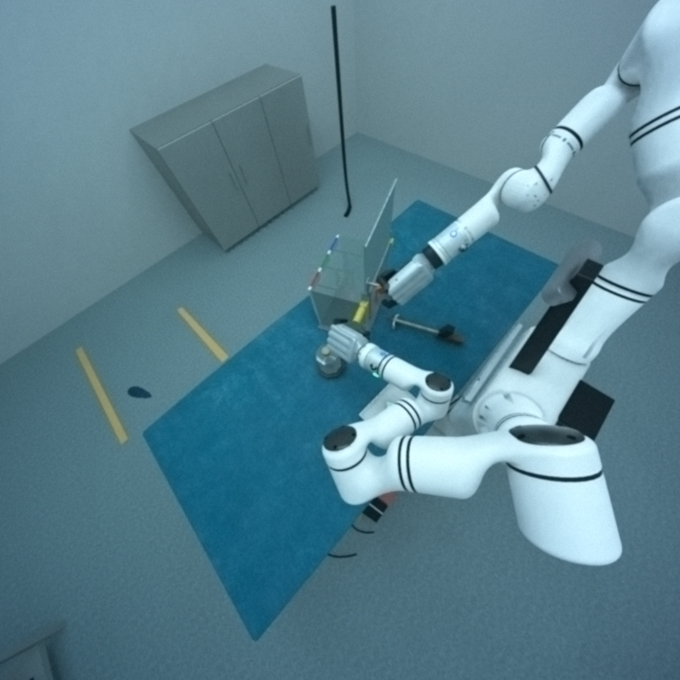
Under 600 millimeters from the camera, the surface at (456, 552)?
(1) No (2) Yes
Answer:
(1) No
Could you work out the distance between the surface at (672, 450) and the surface at (426, 621)?
(1) 724 millimeters (2) 1517 millimeters (3) 165 millimeters (4) 345 millimeters
Answer:
(2) 1517 millimeters
Looking at this photo, what's the depth of the surface at (426, 621)?
(1) 648 millimeters (2) 1081 millimeters
Answer:
(2) 1081 millimeters
